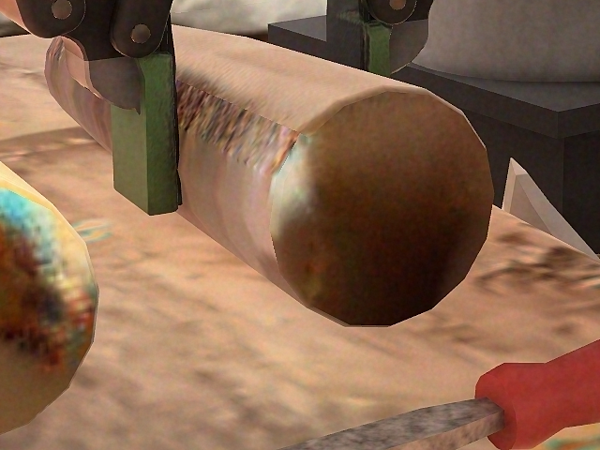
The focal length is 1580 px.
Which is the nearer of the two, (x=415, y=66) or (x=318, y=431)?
(x=318, y=431)

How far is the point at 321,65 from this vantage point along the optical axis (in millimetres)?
349

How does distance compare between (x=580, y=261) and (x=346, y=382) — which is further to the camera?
(x=580, y=261)

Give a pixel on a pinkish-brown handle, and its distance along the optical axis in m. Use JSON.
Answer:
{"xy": [355, 239], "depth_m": 0.323}

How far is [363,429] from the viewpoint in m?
0.27

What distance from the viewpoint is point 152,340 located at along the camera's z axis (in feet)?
1.09

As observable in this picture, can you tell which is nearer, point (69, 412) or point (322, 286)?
point (69, 412)

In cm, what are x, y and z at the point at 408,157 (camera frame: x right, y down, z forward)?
(2.2, -1.4, 32.3)

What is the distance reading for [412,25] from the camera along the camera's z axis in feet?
1.26

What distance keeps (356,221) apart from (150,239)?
86 millimetres

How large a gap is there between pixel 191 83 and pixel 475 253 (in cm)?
8.3

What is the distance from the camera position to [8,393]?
287mm

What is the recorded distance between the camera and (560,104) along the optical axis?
68.7 centimetres

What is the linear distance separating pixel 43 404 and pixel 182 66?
0.401ft

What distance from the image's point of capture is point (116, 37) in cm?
34.9

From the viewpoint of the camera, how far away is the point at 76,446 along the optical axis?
11.27 inches

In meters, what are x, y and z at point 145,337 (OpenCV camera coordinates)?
(-0.032, 0.024, 0.334)

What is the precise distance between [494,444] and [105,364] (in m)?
0.09
